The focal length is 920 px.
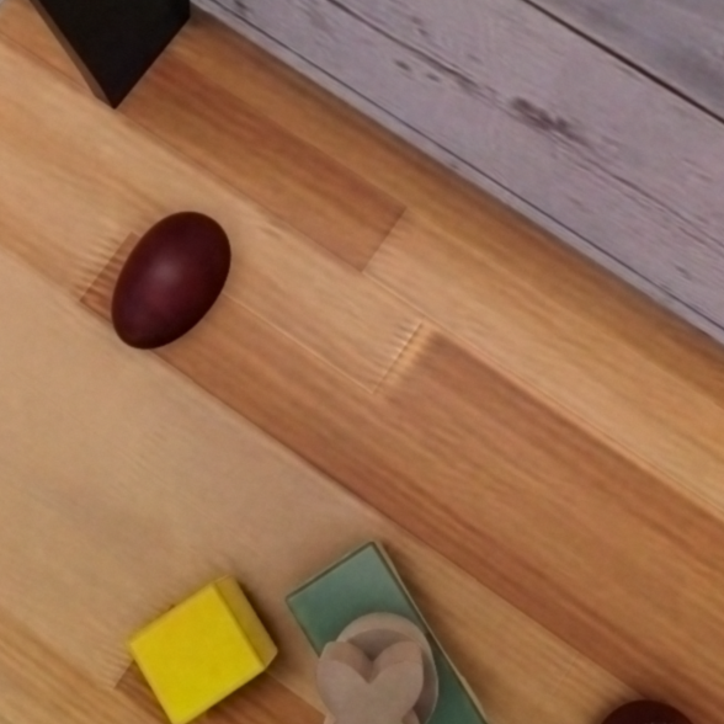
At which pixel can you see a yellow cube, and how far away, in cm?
(219, 647), 26.4 cm

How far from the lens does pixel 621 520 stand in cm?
29.3

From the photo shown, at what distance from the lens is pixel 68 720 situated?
0.956 feet

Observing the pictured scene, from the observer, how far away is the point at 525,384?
0.984 feet

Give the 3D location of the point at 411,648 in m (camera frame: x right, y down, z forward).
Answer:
(0.012, 0.068, 0.221)

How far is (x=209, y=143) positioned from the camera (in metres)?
0.32

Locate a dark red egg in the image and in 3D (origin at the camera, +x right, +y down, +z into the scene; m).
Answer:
(148, 285), at (-0.068, -0.025, 0.294)

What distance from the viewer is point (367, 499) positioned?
11.69 inches

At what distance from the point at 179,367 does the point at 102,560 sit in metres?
0.07

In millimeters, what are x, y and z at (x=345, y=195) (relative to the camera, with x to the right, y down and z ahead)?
(-6, -57, 311)

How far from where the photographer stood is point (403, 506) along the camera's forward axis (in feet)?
0.97

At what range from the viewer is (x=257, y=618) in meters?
0.29

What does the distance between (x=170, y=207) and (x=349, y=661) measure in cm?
17.0

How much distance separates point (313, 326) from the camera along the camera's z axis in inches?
12.02

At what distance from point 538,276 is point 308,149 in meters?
0.09

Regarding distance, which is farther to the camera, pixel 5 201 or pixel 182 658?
pixel 5 201

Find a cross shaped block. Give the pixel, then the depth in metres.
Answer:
(370, 702), 0.204 metres

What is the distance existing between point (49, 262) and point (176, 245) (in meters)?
0.05

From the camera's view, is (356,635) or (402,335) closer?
(356,635)
